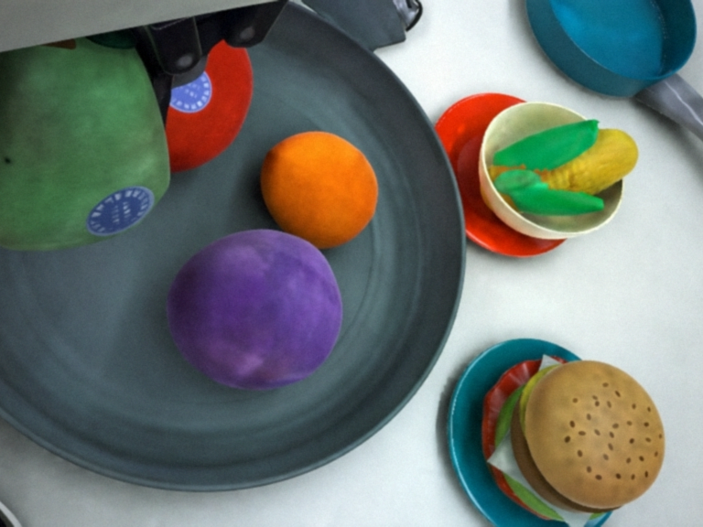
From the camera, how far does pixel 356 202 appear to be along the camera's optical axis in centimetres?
33.0

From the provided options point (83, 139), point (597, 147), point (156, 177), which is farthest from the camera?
point (597, 147)

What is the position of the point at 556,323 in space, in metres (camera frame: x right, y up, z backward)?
(0.113, -0.033, -0.405)

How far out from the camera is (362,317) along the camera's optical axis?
14.22 inches

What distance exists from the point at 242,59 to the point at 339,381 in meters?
0.15

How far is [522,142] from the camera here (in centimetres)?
38.9

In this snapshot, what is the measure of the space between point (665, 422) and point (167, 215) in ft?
0.95

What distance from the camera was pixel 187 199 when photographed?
1.159ft

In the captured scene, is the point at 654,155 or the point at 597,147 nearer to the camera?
the point at 597,147

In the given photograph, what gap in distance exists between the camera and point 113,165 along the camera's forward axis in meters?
0.19

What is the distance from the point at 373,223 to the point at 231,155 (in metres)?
0.08

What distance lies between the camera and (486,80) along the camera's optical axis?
447mm

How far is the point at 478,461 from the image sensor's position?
0.36 m

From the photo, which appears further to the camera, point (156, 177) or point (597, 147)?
point (597, 147)

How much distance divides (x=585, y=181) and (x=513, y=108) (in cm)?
5.8

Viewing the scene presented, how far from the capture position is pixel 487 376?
0.37 m

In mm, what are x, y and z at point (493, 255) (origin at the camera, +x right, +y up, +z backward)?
(79, 4, -407)
